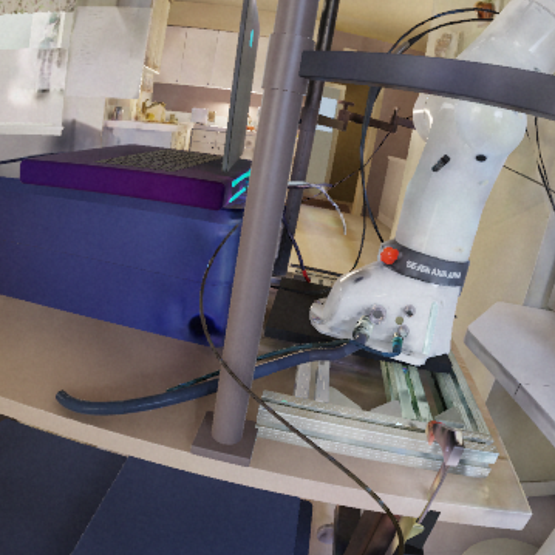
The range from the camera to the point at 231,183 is 56.6 centimeters.
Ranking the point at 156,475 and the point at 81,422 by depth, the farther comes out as the point at 156,475.
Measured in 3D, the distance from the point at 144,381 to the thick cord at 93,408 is 10.4 centimeters.
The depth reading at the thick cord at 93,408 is 44.0 centimeters.
